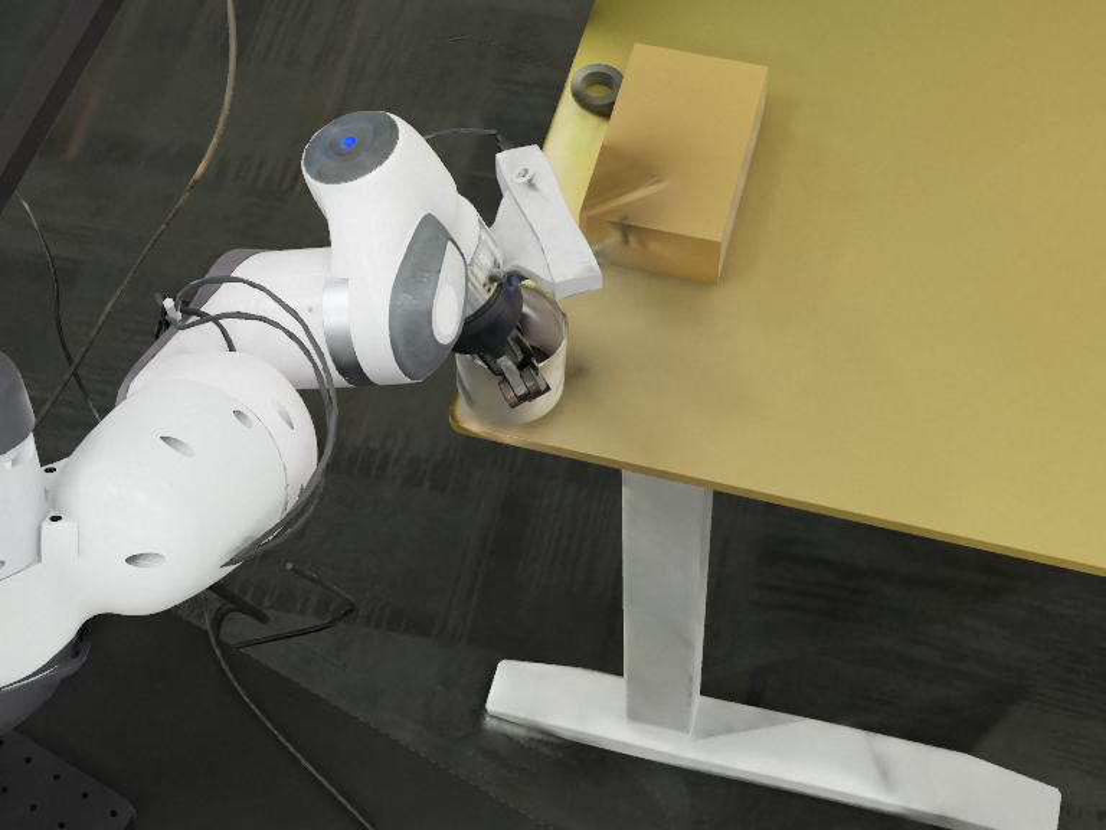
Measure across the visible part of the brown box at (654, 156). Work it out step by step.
True size ~ 13.0 cm
Edge pixels: (602, 142), (744, 181)
Apparent size = sqrt((744 - 602)**2 + (181 - 142)**2) = 147 px
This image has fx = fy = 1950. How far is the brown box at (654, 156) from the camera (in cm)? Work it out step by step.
Distance from the camera = focal length * true size / apparent size = 1950 * 13.0 / 147 = 172.4 cm
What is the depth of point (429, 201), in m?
1.313
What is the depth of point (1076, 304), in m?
1.700
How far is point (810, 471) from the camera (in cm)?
160.7
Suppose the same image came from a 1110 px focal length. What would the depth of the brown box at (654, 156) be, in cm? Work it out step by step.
Distance from the camera = focal length * true size / apparent size = 1110 * 13.0 / 147 = 98.2 cm
